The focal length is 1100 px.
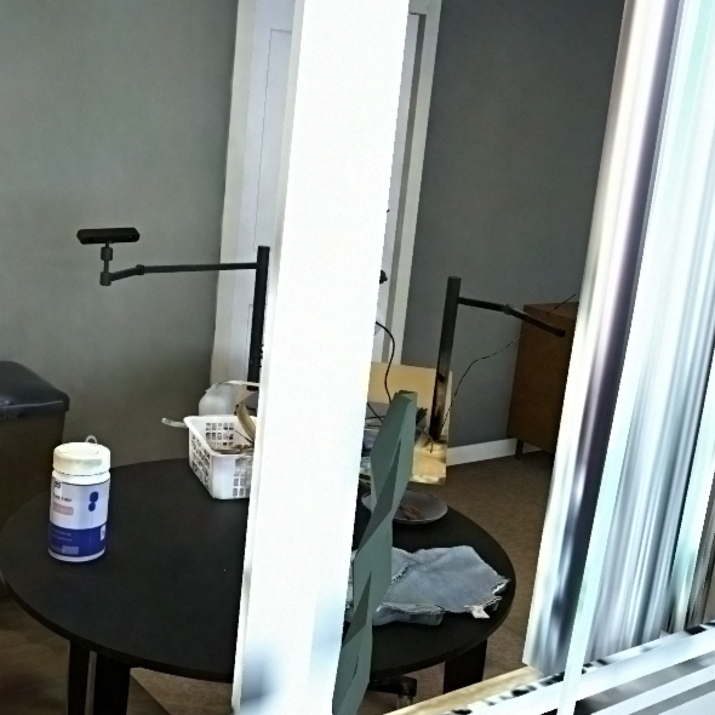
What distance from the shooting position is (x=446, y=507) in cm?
255.7

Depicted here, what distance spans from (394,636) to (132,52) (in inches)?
100.09

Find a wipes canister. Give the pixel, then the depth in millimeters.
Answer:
[83,519], 2121 millimeters

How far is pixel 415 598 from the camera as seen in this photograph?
6.948 feet

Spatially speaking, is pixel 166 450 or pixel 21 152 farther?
pixel 166 450

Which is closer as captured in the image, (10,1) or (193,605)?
(193,605)

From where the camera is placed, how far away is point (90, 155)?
12.475ft

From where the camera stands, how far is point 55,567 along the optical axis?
210.9 cm

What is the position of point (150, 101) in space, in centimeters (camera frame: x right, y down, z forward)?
(-73.0, -90.5, 388.9)

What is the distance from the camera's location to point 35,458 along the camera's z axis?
345.1 cm

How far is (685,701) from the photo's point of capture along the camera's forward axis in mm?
1659

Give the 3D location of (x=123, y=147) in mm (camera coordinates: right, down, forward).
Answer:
(-824, -739, 3868)

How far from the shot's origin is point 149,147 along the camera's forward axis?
3930mm

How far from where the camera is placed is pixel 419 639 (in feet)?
6.496

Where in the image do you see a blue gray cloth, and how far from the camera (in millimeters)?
(423, 589), 2151 millimeters

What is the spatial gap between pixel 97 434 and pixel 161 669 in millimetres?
2376

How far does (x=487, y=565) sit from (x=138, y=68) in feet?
7.704

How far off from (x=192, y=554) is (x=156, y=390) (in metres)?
2.032

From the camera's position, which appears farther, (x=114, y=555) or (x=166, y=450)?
(x=166, y=450)
